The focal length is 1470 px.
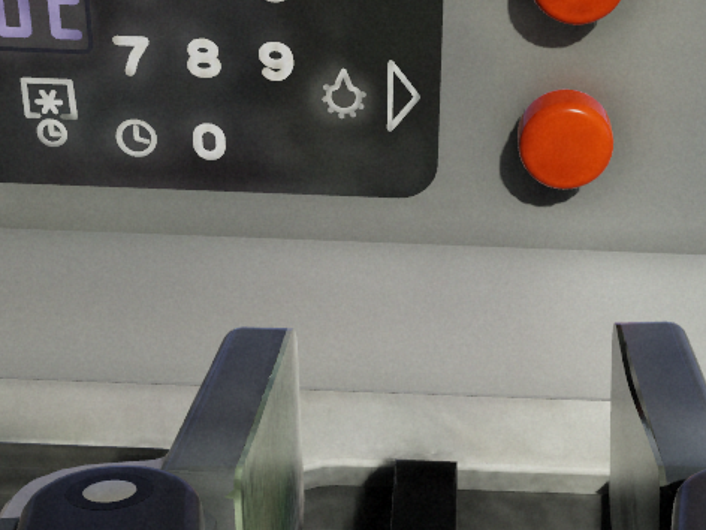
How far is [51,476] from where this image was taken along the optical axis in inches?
4.72

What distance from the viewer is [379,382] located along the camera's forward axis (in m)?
0.23

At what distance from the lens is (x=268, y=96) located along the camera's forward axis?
9.05 inches

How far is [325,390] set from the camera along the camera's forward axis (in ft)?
0.75

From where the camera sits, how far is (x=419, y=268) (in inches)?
9.40

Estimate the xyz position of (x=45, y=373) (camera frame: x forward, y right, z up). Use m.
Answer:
(0.233, -0.048, -0.017)

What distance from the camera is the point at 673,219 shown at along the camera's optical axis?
23.5 cm

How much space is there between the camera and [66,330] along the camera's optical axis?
0.24 meters

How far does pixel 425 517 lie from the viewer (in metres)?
0.20

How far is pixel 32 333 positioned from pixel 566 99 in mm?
91

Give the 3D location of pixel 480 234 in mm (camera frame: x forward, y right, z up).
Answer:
(239, 21, 5)

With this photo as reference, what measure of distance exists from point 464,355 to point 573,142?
0.125 feet

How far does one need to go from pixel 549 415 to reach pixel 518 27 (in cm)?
5.9

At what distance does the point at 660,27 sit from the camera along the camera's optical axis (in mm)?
219

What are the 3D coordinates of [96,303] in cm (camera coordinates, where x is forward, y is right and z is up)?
(23.8, -4.1, -0.6)
